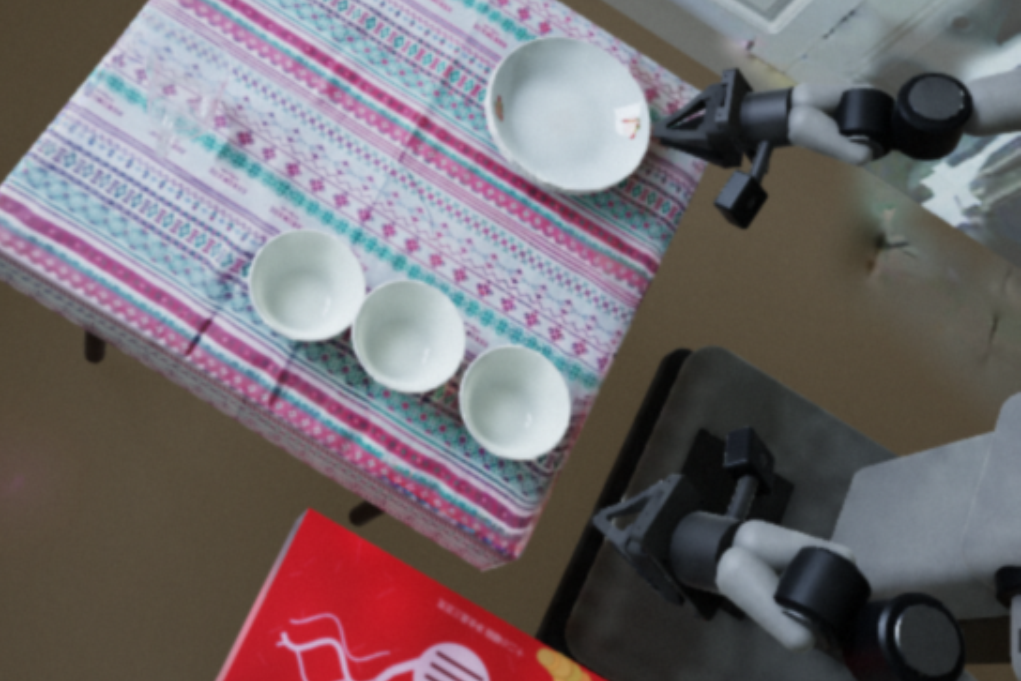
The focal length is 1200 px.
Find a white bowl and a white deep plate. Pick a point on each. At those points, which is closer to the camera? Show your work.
White bowl: at (530, 396), depth ≈ 115.1 cm
White deep plate: at (560, 79), depth ≈ 128.5 cm
Depths: 115.1 < 128.5
Closer: white bowl
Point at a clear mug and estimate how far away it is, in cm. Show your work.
Location: (186, 111)
Edges: (186, 26), (192, 138)
Span in pixels = √((192 - 186)² + (138 - 26)²) = 112 px
True span ≈ 11.1 cm
Depth = focal length × true span / span in pixels = 1200 × 11.1 / 112 = 118.9 cm
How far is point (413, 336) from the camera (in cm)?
114.9
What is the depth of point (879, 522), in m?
1.302
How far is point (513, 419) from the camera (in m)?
1.146
